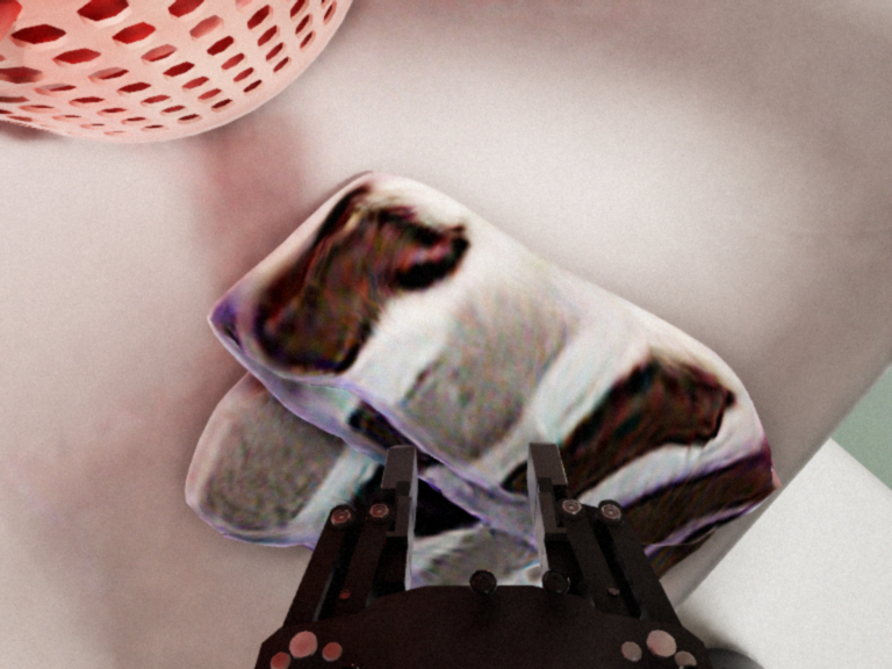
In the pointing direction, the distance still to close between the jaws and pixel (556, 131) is eleven centimetres.
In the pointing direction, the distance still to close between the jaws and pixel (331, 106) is eleven centimetres.
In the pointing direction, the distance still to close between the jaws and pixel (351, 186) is seven centimetres.
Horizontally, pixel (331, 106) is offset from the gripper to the left.
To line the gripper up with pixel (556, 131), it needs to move four centimetres to the right.
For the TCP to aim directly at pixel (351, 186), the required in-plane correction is four centimetres to the left and seven centimetres up.
